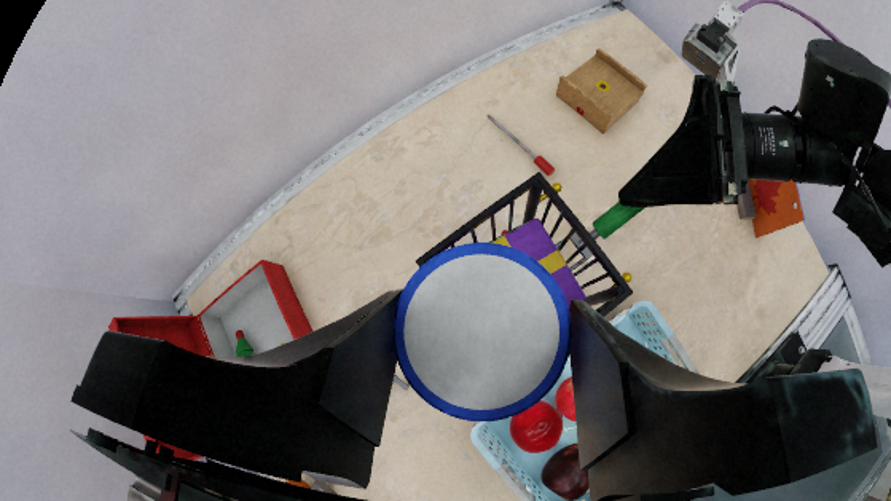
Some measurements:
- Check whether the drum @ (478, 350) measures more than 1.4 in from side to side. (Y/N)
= Y.
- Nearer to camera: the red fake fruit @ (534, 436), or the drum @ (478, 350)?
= drum
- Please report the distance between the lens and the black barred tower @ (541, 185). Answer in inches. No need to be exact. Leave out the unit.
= 9
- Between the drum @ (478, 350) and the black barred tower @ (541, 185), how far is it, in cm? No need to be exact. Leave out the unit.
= 13
